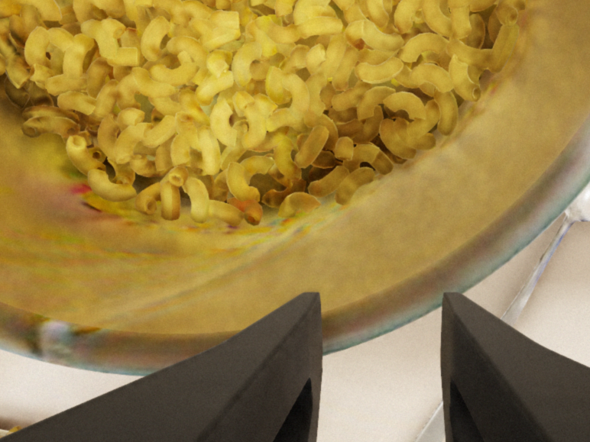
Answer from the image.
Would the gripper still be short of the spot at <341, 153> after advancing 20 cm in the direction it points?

no

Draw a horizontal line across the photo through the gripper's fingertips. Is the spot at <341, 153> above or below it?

above

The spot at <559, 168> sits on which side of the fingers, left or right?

right

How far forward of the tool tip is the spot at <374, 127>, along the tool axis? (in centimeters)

10.5 cm

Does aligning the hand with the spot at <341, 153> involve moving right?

no

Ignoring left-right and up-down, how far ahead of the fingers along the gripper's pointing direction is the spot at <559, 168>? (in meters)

0.026 m

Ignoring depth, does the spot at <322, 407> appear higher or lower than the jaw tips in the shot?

lower

